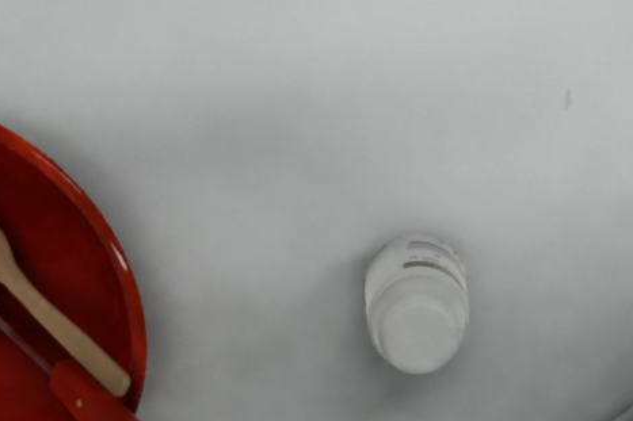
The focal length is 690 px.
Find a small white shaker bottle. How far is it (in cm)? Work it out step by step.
Position in the image: (407, 322)
Edges: (366, 306), (467, 301)
Apparent span = √((467 - 366)² + (306 - 301)²) = 101 px
True span ≈ 3.6 cm
Depth = focal length · true span / apparent span = 690 · 3.6 / 101 = 24.6 cm
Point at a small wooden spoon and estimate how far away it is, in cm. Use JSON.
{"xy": [75, 340], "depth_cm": 25.3}
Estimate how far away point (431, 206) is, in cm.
29.0
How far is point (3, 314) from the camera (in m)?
0.298
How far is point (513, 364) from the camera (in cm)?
30.6
